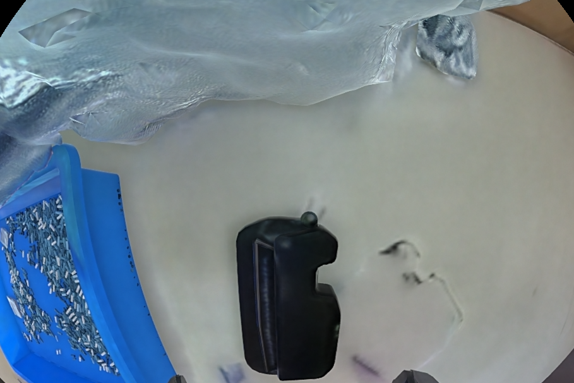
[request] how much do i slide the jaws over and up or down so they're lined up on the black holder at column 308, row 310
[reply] 1.1 cm right; 1.2 cm up
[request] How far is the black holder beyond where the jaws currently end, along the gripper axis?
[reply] 3.7 cm
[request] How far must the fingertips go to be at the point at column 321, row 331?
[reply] 3.9 cm
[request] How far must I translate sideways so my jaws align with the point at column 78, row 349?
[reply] 23.8 cm left
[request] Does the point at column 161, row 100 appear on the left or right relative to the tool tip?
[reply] left
